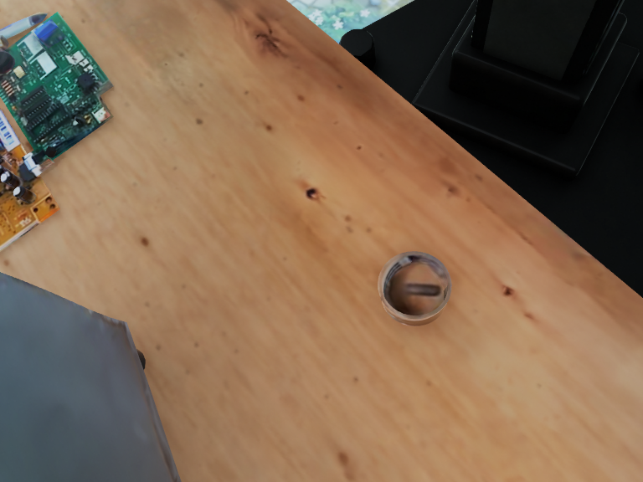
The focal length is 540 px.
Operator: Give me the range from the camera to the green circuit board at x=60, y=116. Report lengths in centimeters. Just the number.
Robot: 42.5
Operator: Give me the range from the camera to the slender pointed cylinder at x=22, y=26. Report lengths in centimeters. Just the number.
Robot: 46.0
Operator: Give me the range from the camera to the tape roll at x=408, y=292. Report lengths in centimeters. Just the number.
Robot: 33.8
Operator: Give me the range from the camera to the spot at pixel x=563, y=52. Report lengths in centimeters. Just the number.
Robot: 62.4
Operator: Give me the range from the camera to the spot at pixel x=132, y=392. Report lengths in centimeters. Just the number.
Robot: 29.2
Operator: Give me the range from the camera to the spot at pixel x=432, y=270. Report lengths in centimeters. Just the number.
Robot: 33.4
